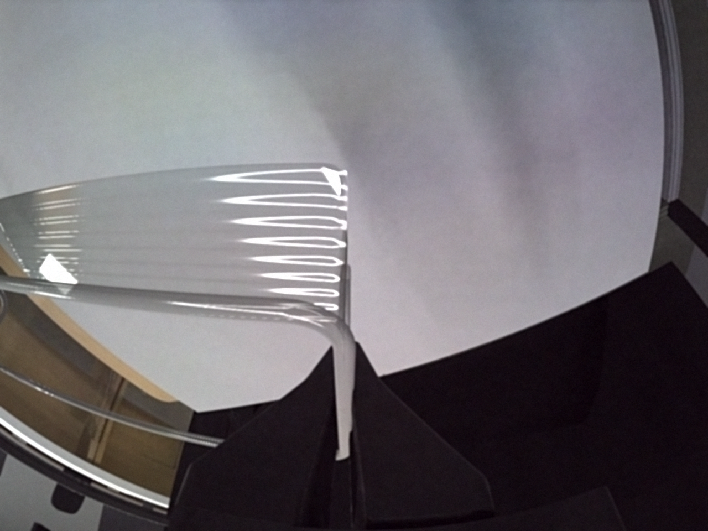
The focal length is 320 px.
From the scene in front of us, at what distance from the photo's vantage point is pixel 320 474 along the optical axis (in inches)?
3.18

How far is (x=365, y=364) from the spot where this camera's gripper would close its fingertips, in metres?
0.027

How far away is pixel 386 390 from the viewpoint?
71 mm

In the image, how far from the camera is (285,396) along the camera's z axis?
6.6cm

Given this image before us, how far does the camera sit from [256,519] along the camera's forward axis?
32 mm

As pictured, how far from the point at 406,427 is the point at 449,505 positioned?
2.1 centimetres

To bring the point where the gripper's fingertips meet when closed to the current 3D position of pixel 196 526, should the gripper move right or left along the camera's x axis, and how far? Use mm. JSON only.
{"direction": "left", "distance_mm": 19}

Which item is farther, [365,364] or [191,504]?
[365,364]

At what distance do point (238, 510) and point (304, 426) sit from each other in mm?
23

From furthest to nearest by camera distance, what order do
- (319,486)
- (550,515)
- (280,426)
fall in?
(319,486), (280,426), (550,515)

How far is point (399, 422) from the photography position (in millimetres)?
57

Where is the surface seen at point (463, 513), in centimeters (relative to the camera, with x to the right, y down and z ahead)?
(1.5, 3.4, 3.3)

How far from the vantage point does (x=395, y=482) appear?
4.0cm

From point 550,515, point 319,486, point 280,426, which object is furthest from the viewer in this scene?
point 319,486

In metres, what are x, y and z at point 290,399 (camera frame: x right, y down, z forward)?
(-0.014, 0.029, 0.065)

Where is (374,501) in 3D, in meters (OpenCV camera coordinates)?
(0.003, 0.032, 0.036)

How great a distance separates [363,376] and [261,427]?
33 millimetres

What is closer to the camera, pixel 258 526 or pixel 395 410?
pixel 258 526

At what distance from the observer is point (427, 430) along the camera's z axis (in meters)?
0.054

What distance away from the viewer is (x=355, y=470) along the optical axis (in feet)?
0.269

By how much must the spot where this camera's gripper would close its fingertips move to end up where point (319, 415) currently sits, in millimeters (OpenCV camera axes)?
(-4, -2, -54)

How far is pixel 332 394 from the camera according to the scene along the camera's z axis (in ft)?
0.234

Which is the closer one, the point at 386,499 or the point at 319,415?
the point at 386,499

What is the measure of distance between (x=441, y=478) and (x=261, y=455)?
2.9 cm

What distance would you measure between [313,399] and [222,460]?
0.027m
